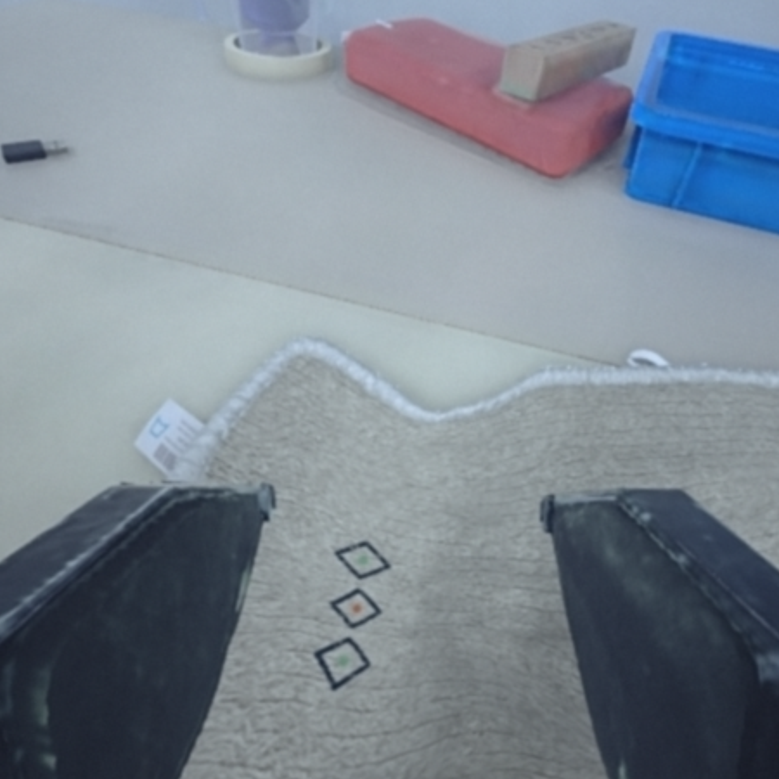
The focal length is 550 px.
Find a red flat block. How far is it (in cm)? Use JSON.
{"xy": [405, 66], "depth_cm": 44.8}
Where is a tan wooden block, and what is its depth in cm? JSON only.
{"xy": [601, 47], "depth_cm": 42.6}
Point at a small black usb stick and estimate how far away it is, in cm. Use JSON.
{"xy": [32, 148], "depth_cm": 35.3}
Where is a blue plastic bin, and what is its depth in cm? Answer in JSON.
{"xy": [731, 130], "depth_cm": 33.1}
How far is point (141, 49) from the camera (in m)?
0.529
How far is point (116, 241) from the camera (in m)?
0.299
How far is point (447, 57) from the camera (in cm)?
45.1
